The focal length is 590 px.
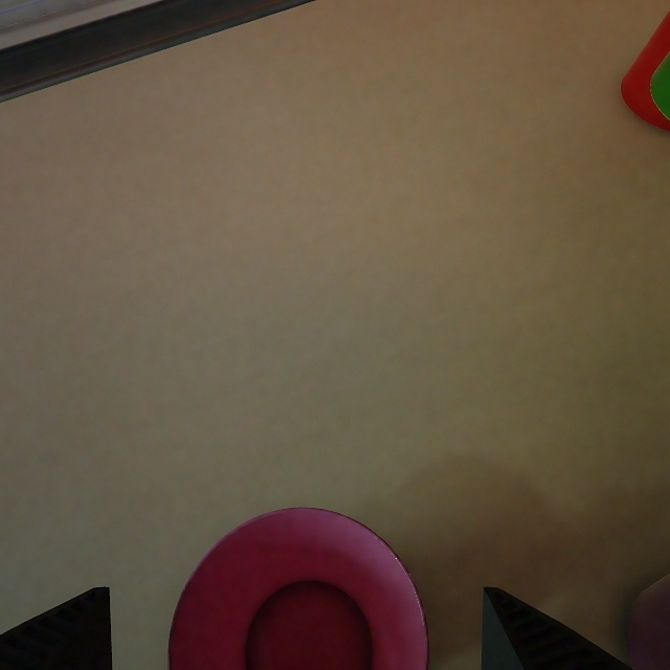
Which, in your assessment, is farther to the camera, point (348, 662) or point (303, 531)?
point (348, 662)

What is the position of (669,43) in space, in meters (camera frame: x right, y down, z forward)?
(0.210, -0.183, 0.371)

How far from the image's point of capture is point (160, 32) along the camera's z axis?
0.452m

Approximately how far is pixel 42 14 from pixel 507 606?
44.3 centimetres

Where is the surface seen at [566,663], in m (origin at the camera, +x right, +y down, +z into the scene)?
(0.055, 0.078, 0.139)

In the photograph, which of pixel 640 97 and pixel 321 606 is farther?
pixel 640 97

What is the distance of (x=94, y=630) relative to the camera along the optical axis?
161 millimetres

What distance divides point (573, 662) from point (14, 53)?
478mm

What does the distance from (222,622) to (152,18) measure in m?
0.421

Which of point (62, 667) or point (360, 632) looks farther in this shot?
point (360, 632)

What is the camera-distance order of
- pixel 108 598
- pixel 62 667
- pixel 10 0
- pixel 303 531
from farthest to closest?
1. pixel 10 0
2. pixel 303 531
3. pixel 108 598
4. pixel 62 667

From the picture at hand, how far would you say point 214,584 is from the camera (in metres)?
0.198

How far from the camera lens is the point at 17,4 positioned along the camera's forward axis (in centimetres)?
39.2

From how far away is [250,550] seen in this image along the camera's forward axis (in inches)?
8.08

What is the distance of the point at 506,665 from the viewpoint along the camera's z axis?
0.149m

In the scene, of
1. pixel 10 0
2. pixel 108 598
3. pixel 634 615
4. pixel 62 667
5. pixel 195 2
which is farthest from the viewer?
pixel 195 2

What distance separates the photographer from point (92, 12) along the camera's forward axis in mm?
418

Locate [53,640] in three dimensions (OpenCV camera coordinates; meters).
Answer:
(-0.070, 0.076, 0.147)

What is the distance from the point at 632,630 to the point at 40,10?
1.599 feet

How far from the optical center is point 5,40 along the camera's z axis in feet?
1.325

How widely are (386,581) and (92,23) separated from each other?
425 millimetres

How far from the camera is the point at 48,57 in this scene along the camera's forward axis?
0.425 meters
